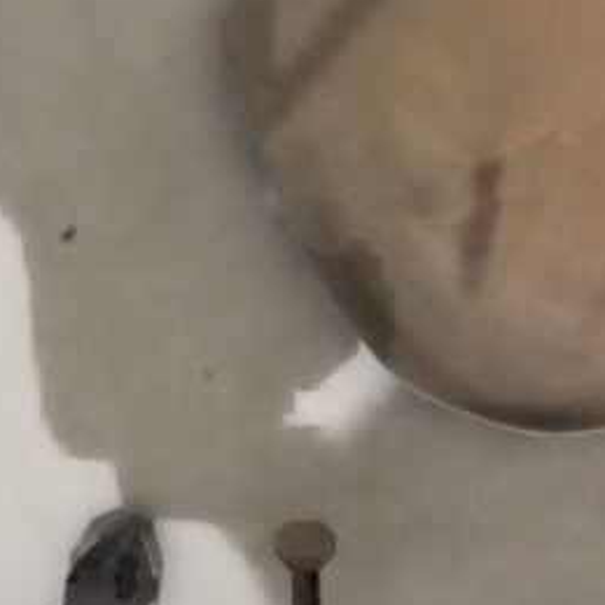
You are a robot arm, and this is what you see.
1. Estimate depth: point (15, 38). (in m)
About 0.154 metres
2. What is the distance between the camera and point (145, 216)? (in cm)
About 16.7 centimetres
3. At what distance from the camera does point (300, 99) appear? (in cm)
About 13.6 centimetres
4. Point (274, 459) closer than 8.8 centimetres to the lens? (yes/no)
No
